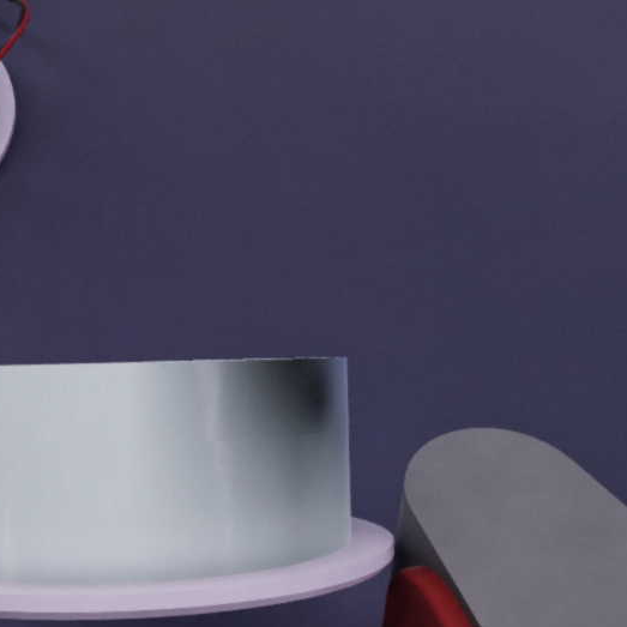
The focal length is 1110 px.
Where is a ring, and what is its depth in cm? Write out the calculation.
Pixel: (200, 446)
Opposite edges: (109, 363), (116, 618)
Apparent size = √((116 − 109)² + (618 − 363)²) = 255 px
Physical size ≈ 2.1 cm
Depth = focal length × physical size / apparent size = 1110 × 2.1 / 255 = 9.1 cm
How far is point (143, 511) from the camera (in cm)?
9.4
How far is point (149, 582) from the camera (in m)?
0.094
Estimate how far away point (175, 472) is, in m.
0.095
